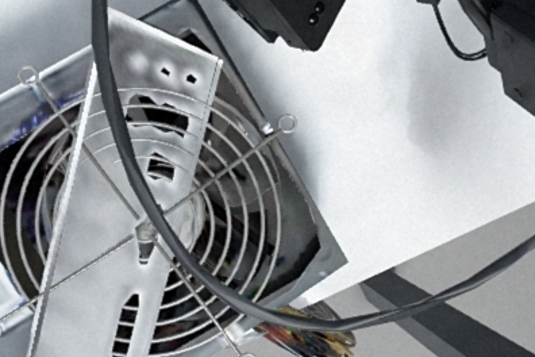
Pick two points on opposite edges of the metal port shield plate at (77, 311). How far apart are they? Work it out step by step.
Real size: about 4.6 cm
Opposite edges: (52, 230), (162, 254)
Size in the image = sqrt((162 - 52)^2 + (254 - 230)^2) = 113 px
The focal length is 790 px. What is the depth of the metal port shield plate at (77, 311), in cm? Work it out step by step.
Distance = focal length * real size / size in the image = 790 * 4.6 / 113 = 32.2 cm
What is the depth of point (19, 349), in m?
0.332
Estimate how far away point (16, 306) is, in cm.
33.1
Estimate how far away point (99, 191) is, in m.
0.329
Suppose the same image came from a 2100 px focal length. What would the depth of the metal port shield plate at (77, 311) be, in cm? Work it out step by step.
Distance = focal length * real size / size in the image = 2100 * 4.6 / 113 = 85.5 cm
